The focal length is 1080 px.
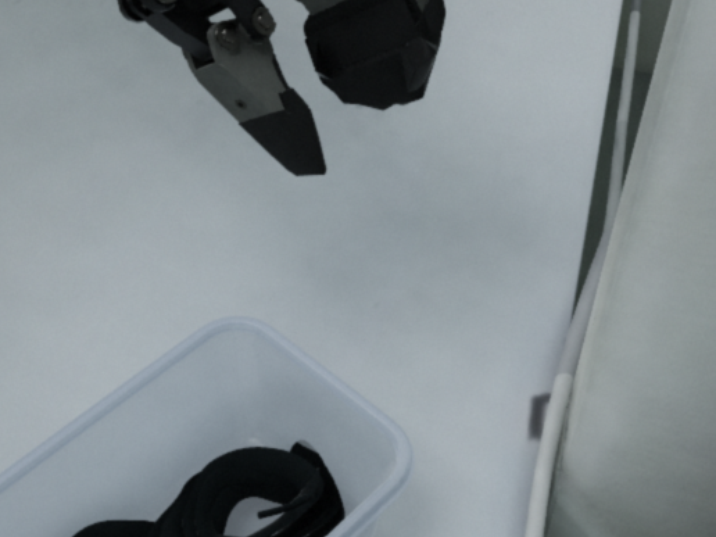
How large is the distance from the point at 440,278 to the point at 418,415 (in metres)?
0.08

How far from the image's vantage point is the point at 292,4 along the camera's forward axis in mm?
664

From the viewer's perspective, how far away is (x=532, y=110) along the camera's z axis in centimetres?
59.3

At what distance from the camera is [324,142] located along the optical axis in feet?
1.86

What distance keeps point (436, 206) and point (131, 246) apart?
0.15 meters

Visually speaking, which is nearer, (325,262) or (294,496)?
(294,496)

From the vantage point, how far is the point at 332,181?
0.55 meters

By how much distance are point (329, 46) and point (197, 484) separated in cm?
16.5

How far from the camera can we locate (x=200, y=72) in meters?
0.35

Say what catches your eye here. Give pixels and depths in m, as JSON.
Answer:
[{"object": "white cable", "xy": [577, 342], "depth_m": 0.459}, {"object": "coiled black flat lace", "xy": [199, 522], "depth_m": 0.371}]

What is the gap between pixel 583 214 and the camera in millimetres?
532

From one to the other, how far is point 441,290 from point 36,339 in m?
0.18

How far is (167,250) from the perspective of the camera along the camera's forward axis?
0.51m

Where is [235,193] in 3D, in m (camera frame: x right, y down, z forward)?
(-0.061, -0.037, 0.536)

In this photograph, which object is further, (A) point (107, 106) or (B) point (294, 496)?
(A) point (107, 106)

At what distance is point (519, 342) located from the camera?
1.543ft

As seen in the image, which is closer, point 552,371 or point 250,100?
point 250,100

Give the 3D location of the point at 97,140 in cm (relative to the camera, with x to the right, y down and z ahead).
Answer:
(-13.6, -6.7, 56.3)
